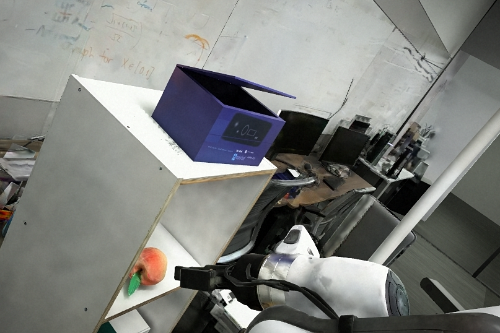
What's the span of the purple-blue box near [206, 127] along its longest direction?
It's 8.7 inches long.
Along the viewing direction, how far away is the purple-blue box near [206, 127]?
I'd say 24.6 inches.
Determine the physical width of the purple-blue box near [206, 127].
It measures about 5.8 inches.
